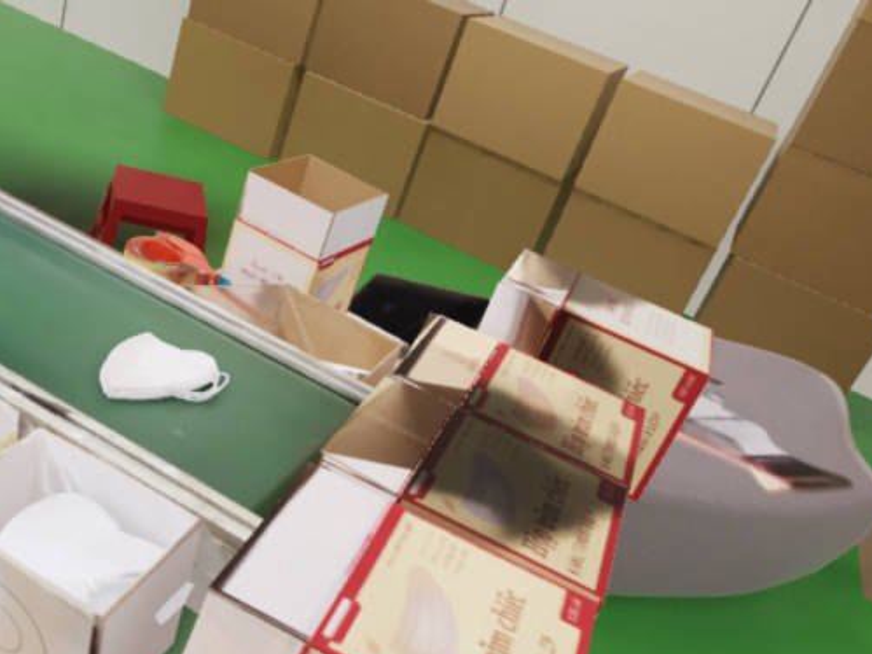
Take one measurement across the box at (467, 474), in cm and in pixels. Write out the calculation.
Physical size ≈ 28.6 cm
Endpoints: (353, 413), (614, 553)
Size in the image = sqrt((614 - 353)^2 + (553 - 413)^2) = 296 px
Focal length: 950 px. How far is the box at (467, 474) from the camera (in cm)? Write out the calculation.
Distance from the camera = focal length * physical size / size in the image = 950 * 28.6 / 296 = 91.8 cm
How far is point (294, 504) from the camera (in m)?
0.817
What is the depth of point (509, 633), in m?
0.753
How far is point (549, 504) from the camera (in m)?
0.932
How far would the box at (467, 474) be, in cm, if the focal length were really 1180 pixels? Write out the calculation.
Distance from the camera = focal length * physical size / size in the image = 1180 * 28.6 / 296 = 114.0 cm
